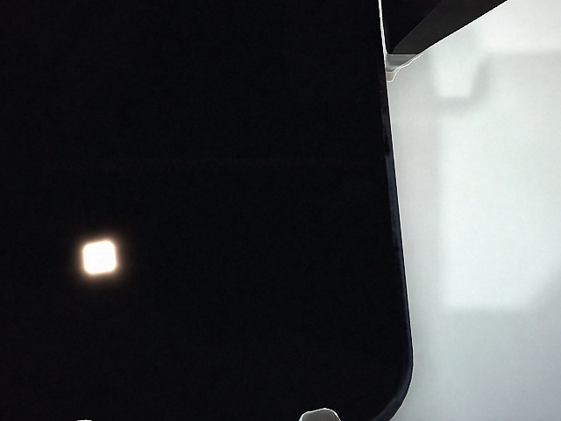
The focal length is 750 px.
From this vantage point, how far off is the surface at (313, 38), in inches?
6.0 in
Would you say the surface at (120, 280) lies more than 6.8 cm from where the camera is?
yes
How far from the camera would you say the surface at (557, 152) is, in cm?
17.6 cm
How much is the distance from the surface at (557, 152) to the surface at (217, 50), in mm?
83 mm
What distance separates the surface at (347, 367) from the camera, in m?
0.129 m
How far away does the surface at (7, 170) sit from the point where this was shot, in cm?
14.0 cm
